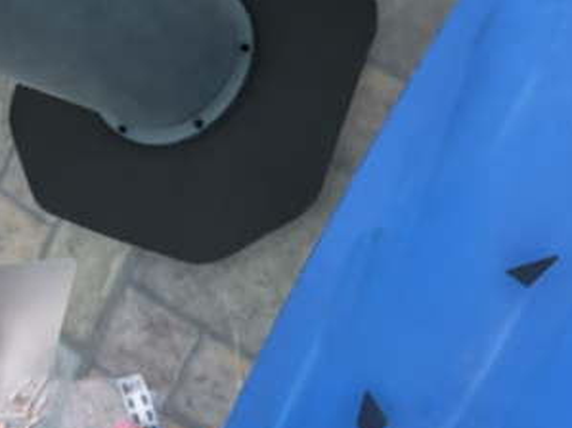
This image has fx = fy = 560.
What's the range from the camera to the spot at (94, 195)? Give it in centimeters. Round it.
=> 67 centimeters from the camera.
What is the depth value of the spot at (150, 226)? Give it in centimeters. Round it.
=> The spot at (150, 226) sits about 65 centimeters away.
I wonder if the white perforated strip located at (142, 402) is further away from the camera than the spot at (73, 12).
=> Yes
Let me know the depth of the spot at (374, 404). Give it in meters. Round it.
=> 0.12 meters from the camera.
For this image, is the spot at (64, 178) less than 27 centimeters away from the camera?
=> No
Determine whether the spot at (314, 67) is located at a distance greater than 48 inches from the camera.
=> No
